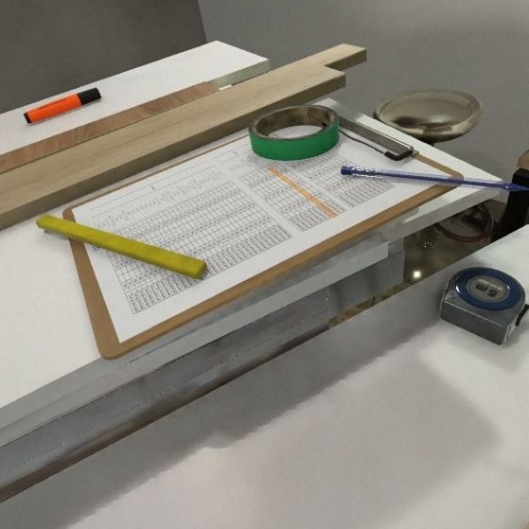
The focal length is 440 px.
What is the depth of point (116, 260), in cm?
38.1
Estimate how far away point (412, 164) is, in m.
0.40
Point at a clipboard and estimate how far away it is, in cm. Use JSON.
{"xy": [271, 231], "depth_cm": 36.9}
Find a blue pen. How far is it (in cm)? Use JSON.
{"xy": [447, 180], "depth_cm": 36.5}
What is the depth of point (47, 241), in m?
0.44
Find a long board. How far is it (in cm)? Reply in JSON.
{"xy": [355, 264], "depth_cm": 36.4}
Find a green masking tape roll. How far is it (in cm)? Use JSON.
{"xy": [275, 149], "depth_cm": 45.0}
